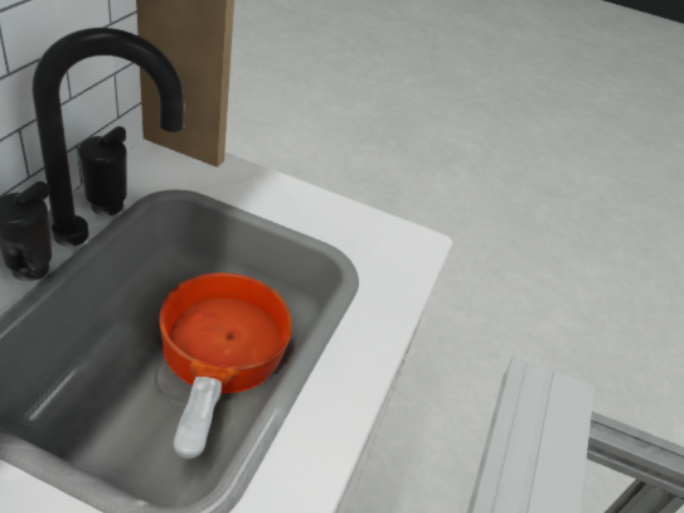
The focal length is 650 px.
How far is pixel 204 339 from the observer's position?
0.450 metres

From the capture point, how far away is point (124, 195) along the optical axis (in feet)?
1.513

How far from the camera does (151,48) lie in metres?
0.368

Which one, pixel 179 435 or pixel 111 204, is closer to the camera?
pixel 179 435

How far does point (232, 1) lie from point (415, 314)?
0.251m

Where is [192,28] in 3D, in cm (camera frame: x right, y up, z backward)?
(-10.9, 16.4, -46.6)

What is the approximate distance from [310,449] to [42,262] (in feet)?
0.669

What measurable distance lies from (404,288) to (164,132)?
0.239m

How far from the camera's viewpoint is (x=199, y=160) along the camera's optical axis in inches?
21.11

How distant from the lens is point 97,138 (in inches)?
17.50

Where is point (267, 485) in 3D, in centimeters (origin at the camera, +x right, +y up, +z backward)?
(-3.9, -11.9, -33.2)

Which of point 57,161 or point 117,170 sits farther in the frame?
point 117,170

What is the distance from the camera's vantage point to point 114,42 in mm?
357

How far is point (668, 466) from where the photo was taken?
36.5 centimetres

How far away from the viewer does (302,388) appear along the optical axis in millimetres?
382

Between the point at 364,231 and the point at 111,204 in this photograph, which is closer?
the point at 111,204

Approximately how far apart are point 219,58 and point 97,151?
0.113m
